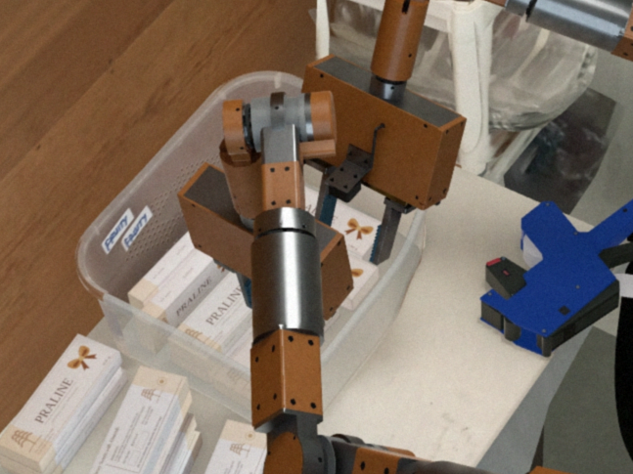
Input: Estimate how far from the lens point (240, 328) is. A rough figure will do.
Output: 2.1 metres
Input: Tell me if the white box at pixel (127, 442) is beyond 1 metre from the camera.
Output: Yes
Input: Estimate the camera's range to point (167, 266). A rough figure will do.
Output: 2.2 metres
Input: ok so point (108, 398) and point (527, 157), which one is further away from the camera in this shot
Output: Point (527, 157)
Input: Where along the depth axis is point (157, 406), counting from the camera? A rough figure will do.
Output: 2.0 metres
